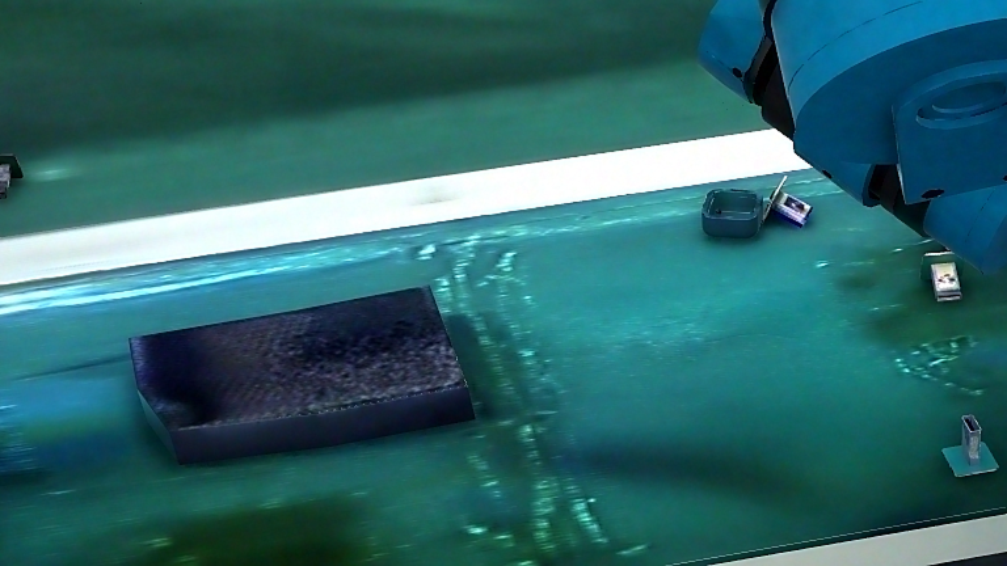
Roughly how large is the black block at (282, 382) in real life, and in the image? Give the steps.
Physical size ≈ 15.8 cm
Edges: (143, 407), (454, 352)
Apparent size = √((454 − 143)² + (407 − 352)²) = 316 px
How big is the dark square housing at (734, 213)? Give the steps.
Physical size ≈ 3.3 cm
Edges: (701, 213), (762, 213)
Apparent size = 762 − 701 = 61 px
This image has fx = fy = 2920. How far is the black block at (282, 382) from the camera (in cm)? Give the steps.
Depth = focal length × physical size / apparent size = 2920 × 15.8 / 316 = 146.0 cm
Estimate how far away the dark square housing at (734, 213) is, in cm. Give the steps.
Depth = focal length × physical size / apparent size = 2920 × 3.3 / 61 = 158.0 cm
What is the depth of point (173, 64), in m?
1.810
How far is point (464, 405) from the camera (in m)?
1.453
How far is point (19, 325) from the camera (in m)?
1.562
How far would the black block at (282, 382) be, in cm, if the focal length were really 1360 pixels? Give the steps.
Depth = focal length × physical size / apparent size = 1360 × 15.8 / 316 = 68.0 cm
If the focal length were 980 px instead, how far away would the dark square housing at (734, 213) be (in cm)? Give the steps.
Depth = focal length × physical size / apparent size = 980 × 3.3 / 61 = 53.0 cm
